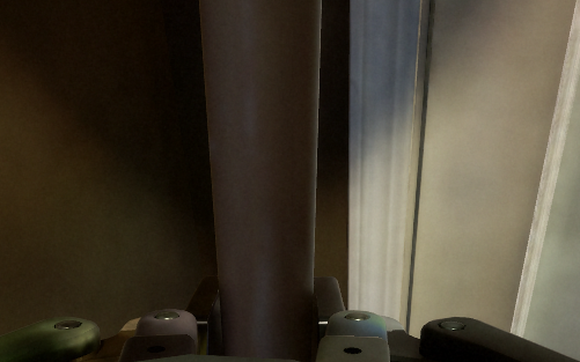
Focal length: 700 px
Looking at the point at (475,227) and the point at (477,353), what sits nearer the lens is the point at (477,353).
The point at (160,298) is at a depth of 73.7 centimeters.
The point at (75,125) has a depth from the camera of 54.7 centimeters.
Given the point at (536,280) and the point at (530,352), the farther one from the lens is the point at (536,280).
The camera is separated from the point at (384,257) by 71.2 centimeters.
